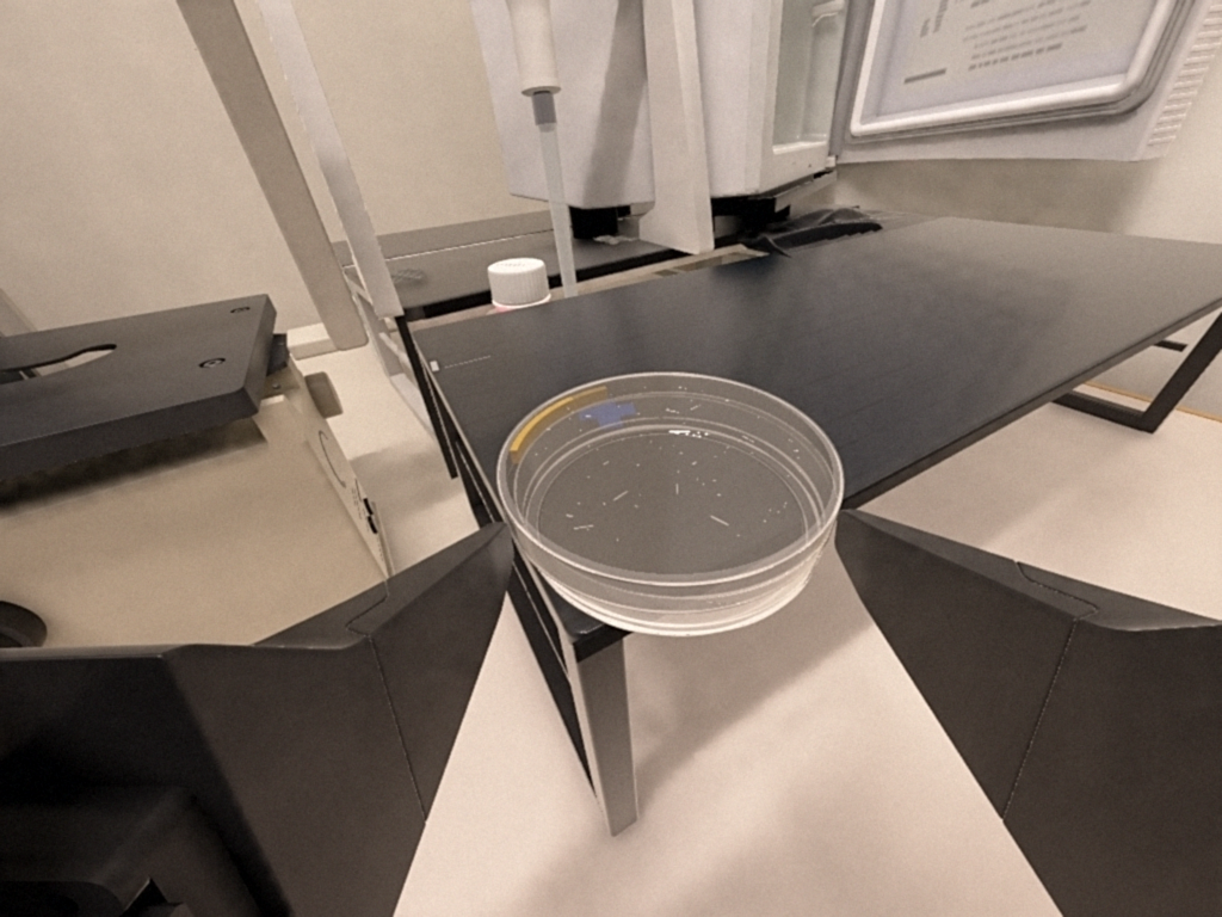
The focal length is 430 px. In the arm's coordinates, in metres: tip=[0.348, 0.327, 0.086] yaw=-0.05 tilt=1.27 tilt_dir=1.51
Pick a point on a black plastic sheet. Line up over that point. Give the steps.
Black plastic sheet: at (783, 242)
Going straight down, the gripper lands at: (665, 562)
Offset right in the picture ≈ 0.137 m
Offset up in the picture ≈ 0.347 m
Picture right, in the arm's axes = (cos(yaw), sin(yaw)) = (cos(-0.05), sin(-0.05)) = (0.999, -0.050)
Picture up, in the arm's axes = (-sin(yaw), cos(yaw)) = (0.050, 0.999)
Move = offset right × picture right + offset up × picture up = 0.137 × (0.999, -0.050) + 0.347 × (0.050, 0.999) = (0.154, 0.340) m
Goal = tip + move = (0.348, 0.327) + (0.154, 0.340) = (0.502, 0.667) m
Length of the move = √(0.154² + 0.340²) = 0.373 m
Lined up before the move (within 0.02 m)? 0.373 ≥ 0.02, so no
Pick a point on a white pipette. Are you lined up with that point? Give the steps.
White pipette: at (535, 20)
Going straight down, the gripper lands at: (665, 562)
Offset right in the picture ≈ -0.054 m
Offset up in the picture ≈ 0.292 m
Picture right, in the arm's axes = (cos(yaw), sin(yaw)) = (cos(-0.05), sin(-0.05)) = (0.999, -0.050)
Picture up, in the arm's axes = (-sin(yaw), cos(yaw)) = (0.050, 0.999)
Move = offset right × picture right + offset up × picture up = -0.054 × (0.999, -0.050) + 0.292 × (0.050, 0.999) = (-0.039, 0.294) m
Goal = tip + move = (0.348, 0.327) + (-0.039, 0.294) = (0.309, 0.621) m
Length of the move = √((-0.039)² + 0.294²) = 0.297 m
Lined up (within 0.02 m)? 0.297 ≥ 0.02, so no
